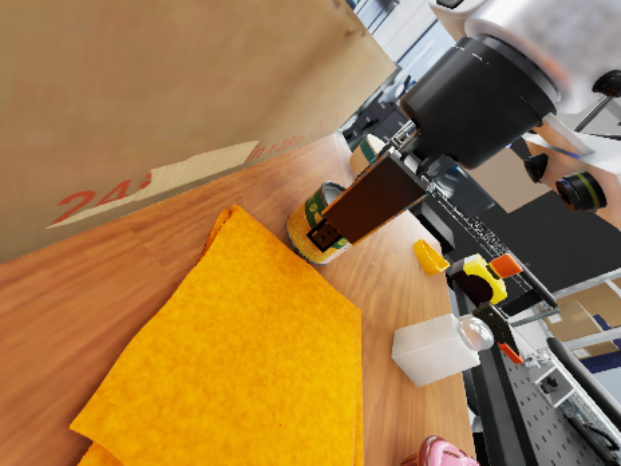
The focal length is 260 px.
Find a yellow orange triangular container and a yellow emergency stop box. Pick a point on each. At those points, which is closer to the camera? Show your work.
Yellow orange triangular container: pixel (426, 260), depth ≈ 41.0 cm
Yellow emergency stop box: pixel (481, 280), depth ≈ 49.2 cm
Comparison: 41.0 < 49.2
Closer to the camera: yellow orange triangular container
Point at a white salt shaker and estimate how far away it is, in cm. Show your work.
Pixel: (439, 342)
Edges: (396, 362), (489, 328)
Apparent span = √((489 - 396)² + (362 - 328)²) = 99 px
Physical span ≈ 8.3 cm
Depth = focal length × physical span / apparent span = 260 × 8.3 / 99 = 21.8 cm
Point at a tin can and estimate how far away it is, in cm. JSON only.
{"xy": [301, 217], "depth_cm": 24.1}
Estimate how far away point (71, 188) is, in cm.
13.0
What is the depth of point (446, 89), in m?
0.157
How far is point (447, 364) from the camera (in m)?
0.215
